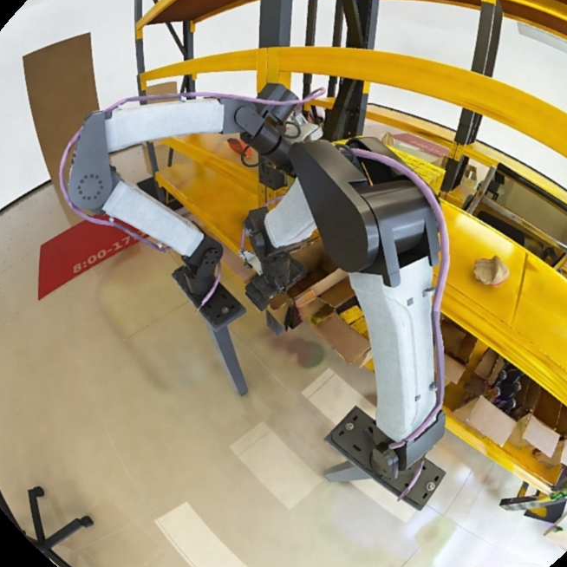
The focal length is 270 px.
Input: Range to point 356,455? [centimetres]
Output: 34.1cm
Input: Check which of the red floor marking @ 84,246 and the open cardboard box @ 341,341 is farther from the camera.
Output: the red floor marking
Input: Tell me which of point 196,485 and point 242,243 sits nearer to the lens.
Output: point 242,243
Input: Point 147,432 nearer to the lens than point 336,55? (yes/no)
Output: no
Input: Guess how far point 495,359 is from the lens. [centimetres]
Output: 55.5cm
Input: Point 290,336 — depth? [centimetres]
Output: 124.8cm
Input: Estimate how far the open cardboard box @ 341,341 lies from point 290,336 in the physical scene. [centimetres]
Output: 63.2cm
